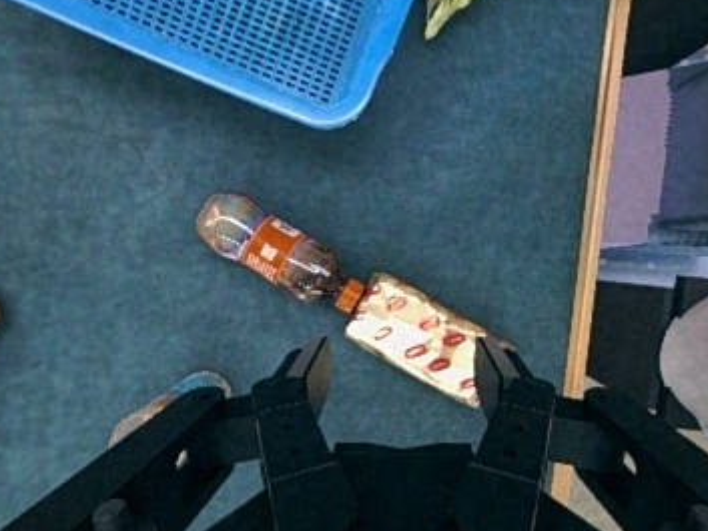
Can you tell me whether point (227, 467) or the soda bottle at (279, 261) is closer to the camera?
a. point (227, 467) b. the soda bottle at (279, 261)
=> a
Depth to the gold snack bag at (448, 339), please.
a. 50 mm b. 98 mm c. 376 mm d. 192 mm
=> c
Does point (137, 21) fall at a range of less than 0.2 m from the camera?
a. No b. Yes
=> a
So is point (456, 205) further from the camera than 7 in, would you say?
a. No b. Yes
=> b
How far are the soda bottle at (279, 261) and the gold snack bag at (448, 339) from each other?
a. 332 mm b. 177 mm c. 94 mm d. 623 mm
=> b
